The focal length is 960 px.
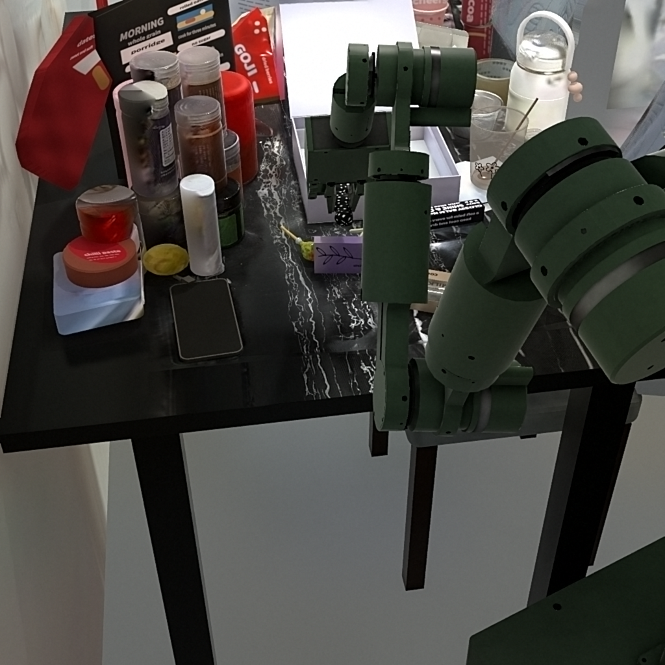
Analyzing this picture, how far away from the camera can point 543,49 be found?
1.51 metres

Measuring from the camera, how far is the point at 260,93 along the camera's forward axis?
1588 mm

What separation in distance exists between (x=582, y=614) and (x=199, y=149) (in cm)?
84.7

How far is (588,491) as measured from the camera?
1.41 m

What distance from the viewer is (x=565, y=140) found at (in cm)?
59.5

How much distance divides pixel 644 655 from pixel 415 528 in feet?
1.55

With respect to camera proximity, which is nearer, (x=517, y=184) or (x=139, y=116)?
(x=517, y=184)

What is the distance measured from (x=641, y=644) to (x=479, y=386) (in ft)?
2.37

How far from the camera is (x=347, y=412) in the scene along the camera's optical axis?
3.752 feet

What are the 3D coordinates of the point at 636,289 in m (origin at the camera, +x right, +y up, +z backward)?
(0.175, 0.025, -0.554)

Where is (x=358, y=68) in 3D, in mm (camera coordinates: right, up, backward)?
(23, 235, -859)

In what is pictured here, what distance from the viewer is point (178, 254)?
4.244ft

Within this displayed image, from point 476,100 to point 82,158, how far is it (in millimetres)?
659

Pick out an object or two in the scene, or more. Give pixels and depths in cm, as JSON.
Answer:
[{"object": "jar", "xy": [157, 175], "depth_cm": 127.1}, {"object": "white tube", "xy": [208, 259], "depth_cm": 129.7}, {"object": "pale blue rectangular case", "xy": [93, 312], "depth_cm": 119.4}]

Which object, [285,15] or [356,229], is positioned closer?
[356,229]

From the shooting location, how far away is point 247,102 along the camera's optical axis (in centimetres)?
142.8

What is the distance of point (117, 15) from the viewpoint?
1375mm

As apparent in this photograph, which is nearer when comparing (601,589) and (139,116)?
(139,116)
